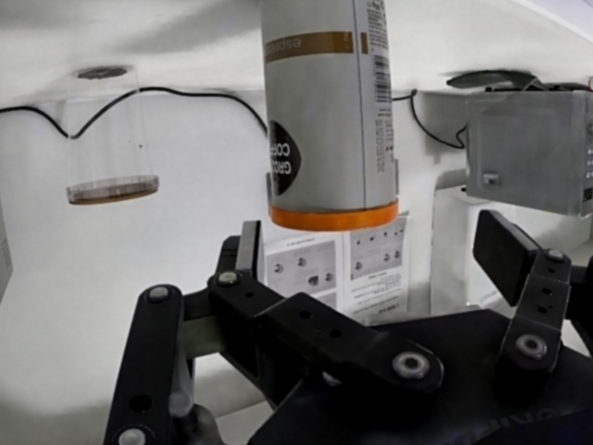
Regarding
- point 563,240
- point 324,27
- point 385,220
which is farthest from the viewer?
point 563,240

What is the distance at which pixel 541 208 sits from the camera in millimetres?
741

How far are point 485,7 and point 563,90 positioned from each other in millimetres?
620

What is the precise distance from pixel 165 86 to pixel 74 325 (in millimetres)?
430

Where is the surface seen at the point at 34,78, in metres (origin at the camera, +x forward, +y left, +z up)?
(0.355, 0.269, 0.148)

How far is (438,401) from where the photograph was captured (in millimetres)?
71

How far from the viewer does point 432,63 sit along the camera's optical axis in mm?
506

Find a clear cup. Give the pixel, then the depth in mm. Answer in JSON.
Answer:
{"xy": [109, 144], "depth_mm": 366}

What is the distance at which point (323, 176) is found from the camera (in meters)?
0.207

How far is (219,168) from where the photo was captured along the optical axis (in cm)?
73.6

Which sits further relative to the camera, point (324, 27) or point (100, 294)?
point (100, 294)

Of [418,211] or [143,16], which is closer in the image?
[143,16]

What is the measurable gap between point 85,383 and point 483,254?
73.9cm

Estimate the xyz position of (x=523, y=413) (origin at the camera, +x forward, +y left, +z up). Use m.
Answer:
(0.066, -0.043, -0.036)

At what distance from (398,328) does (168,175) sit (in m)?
0.652

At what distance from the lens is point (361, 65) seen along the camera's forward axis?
19.7 centimetres

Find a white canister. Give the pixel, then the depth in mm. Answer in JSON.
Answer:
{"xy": [336, 87], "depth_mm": 196}

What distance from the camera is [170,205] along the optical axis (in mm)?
699

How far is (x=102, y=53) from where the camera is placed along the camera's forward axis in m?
0.307
